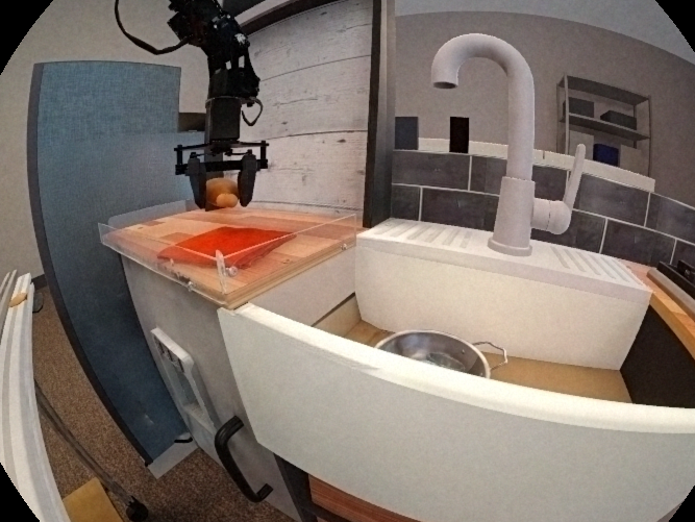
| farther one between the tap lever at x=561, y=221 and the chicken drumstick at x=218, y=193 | The chicken drumstick |
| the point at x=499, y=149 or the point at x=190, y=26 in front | The point at x=190, y=26 |
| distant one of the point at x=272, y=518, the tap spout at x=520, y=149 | The point at x=272, y=518 |
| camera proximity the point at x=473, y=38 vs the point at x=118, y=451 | The point at x=473, y=38 |
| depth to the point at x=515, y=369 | 21.8 centimetres |
